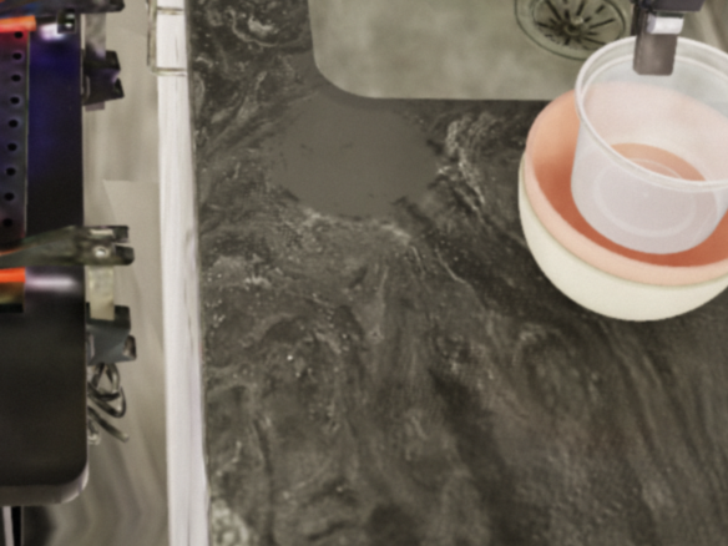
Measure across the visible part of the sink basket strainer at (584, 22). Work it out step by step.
Actual size ≈ 8.1 cm
Edge pixels: (533, 5), (620, 34)
Size in the image = √((620 − 533)² + (34 − 5)²) = 92 px
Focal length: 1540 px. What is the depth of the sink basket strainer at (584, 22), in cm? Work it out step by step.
Distance from the camera = focal length × actual size / size in the image = 1540 × 8.1 / 92 = 135.6 cm
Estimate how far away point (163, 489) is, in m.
1.815
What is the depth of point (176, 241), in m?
1.549
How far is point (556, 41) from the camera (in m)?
1.340
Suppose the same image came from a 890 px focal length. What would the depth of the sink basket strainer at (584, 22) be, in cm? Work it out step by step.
Distance from the camera = focal length × actual size / size in the image = 890 × 8.1 / 92 = 78.4 cm
